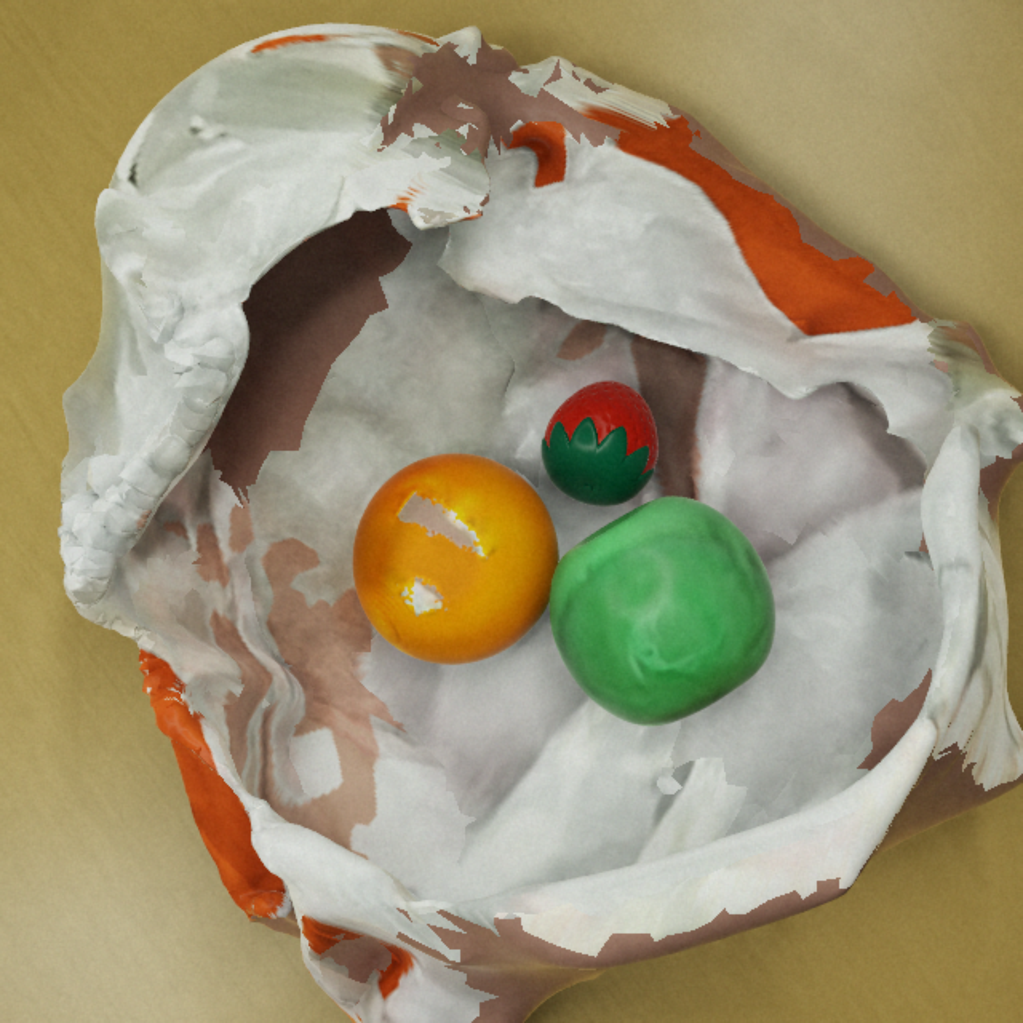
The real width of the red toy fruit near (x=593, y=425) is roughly 1.7 inches.
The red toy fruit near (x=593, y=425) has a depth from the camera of 28.8 inches.
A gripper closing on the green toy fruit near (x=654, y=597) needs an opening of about 3.0 inches.
